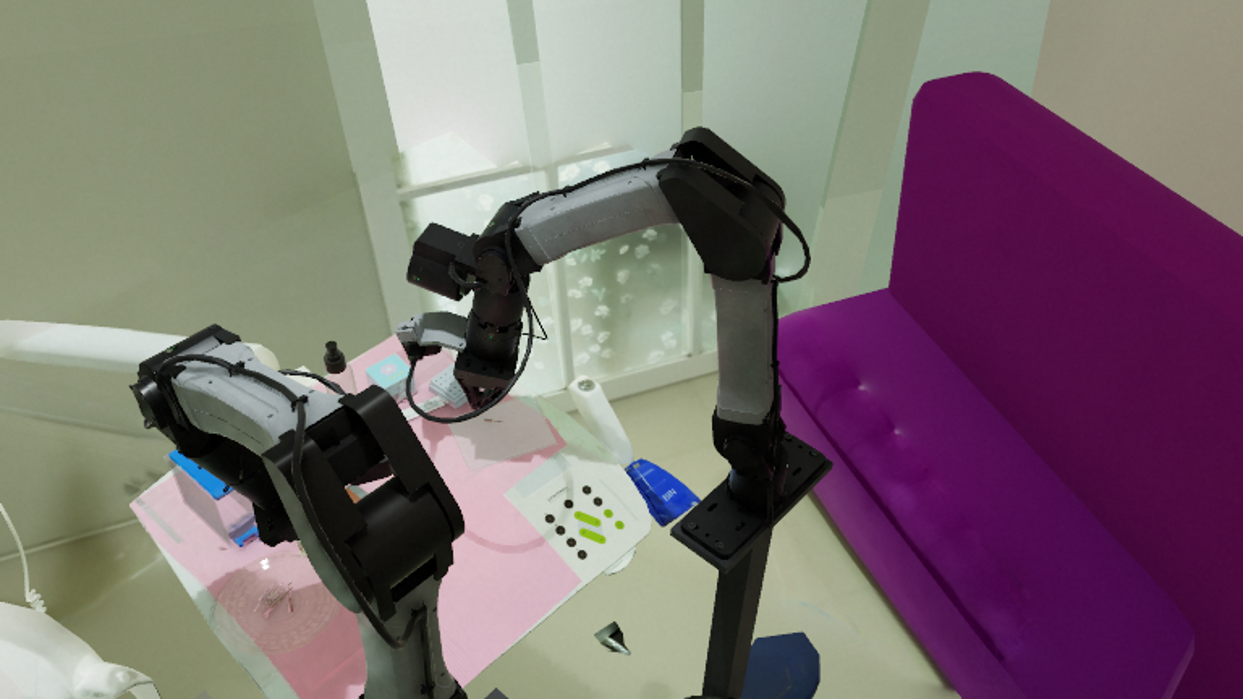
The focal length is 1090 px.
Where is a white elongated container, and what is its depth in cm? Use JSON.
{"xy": [614, 439], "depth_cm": 140.5}
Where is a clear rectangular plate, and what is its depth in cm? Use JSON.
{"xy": [507, 440], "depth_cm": 132.1}
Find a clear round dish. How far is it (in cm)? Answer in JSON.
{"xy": [238, 589], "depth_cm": 115.2}
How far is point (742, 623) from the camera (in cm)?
141.1
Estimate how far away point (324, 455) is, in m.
0.731
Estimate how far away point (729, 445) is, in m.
1.159
